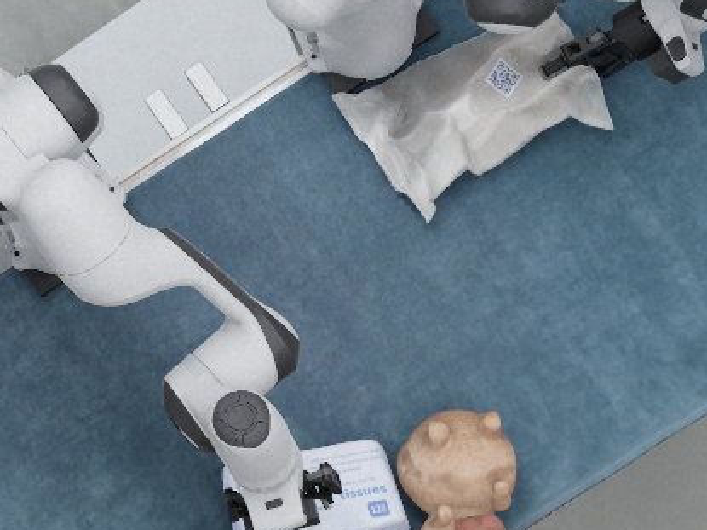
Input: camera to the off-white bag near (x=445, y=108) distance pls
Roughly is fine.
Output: 3.8 m, roughly.
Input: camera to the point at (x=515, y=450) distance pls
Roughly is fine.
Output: 3.7 m, roughly.
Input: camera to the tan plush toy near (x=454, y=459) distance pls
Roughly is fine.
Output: 3.6 m, roughly.
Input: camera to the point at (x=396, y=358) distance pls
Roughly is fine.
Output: 3.7 m, roughly.
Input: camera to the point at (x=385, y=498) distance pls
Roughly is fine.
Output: 3.6 m, roughly.
